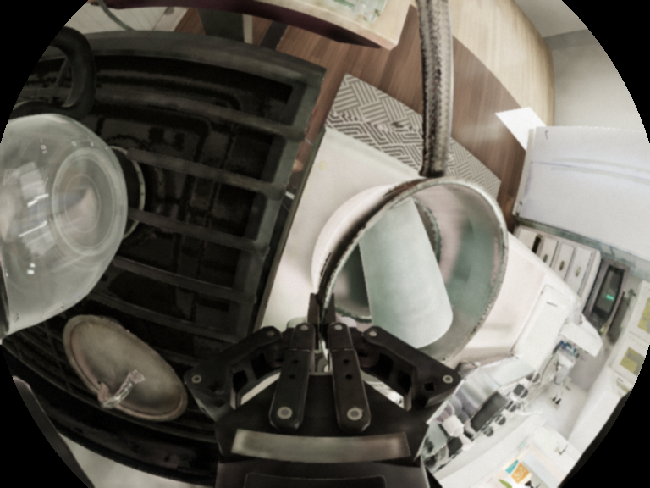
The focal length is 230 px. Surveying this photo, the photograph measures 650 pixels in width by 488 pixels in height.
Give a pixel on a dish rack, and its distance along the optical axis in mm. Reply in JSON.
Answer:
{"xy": [470, 399], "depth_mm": 310}

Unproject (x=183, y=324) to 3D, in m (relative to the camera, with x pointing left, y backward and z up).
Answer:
(0.142, -0.196, -0.080)

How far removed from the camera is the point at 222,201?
0.207m

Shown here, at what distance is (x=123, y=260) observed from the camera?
16.3cm

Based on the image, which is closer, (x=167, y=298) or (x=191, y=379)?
(x=191, y=379)

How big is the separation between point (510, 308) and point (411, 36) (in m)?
1.585

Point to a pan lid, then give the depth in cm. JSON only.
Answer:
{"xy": [132, 379], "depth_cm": 17.4}

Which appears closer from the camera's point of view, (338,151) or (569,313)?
(338,151)

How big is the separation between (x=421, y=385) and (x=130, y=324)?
1.133ft

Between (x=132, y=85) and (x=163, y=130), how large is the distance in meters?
0.072

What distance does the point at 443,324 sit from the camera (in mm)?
192

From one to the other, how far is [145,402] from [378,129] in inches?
53.04

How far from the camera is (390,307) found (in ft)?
0.637

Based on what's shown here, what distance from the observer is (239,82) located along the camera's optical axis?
7.03 inches

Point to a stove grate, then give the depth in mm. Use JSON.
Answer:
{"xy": [257, 246], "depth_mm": 196}

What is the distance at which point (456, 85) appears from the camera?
1.165m

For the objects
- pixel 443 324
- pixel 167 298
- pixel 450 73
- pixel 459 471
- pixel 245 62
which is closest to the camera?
pixel 450 73

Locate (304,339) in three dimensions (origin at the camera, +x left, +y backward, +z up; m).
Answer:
(0.011, -0.114, -0.049)

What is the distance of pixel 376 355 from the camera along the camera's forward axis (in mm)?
117

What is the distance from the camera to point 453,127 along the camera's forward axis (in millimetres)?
1242
